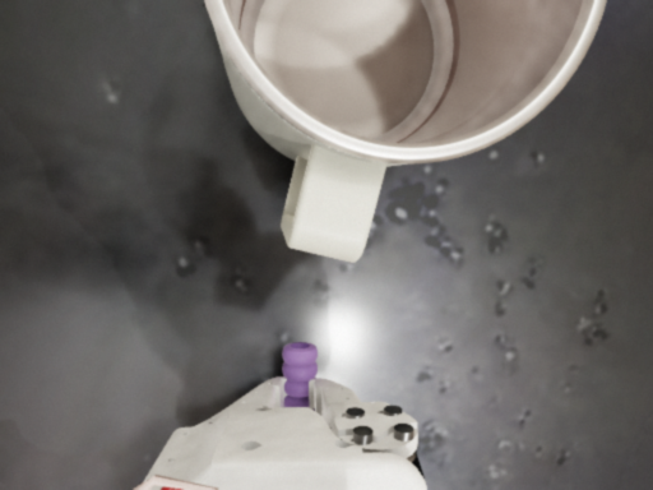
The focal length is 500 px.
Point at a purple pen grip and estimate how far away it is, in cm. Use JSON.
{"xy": [300, 364], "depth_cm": 19.3}
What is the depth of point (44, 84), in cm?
18.5
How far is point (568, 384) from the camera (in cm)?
23.0
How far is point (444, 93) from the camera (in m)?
0.184
